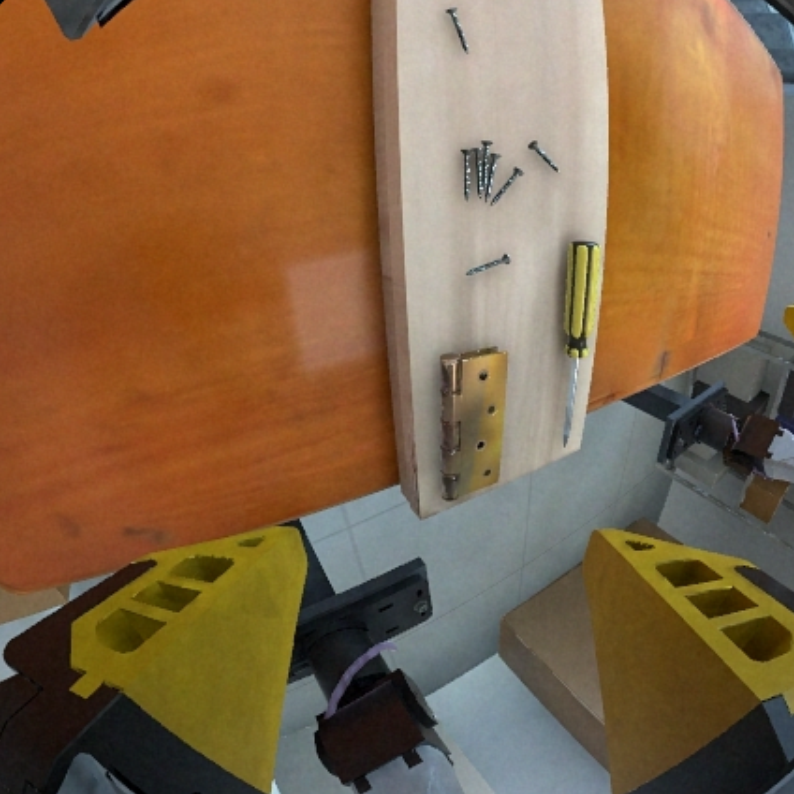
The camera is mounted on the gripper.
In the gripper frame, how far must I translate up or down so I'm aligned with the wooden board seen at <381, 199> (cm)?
up 8.0 centimeters

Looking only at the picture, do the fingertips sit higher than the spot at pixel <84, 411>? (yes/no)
no

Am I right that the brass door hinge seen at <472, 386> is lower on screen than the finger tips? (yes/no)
no

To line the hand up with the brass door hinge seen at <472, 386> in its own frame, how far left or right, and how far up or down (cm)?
right 1.5 centimeters / down 3.1 centimeters

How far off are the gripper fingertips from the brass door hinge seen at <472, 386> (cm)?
16.6 centimeters

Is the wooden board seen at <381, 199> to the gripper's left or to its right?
left

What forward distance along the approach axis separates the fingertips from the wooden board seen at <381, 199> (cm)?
17.7 centimeters

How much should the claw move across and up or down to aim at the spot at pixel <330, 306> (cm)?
left 6.9 centimeters / up 1.9 centimeters

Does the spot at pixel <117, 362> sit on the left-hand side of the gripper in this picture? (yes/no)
yes

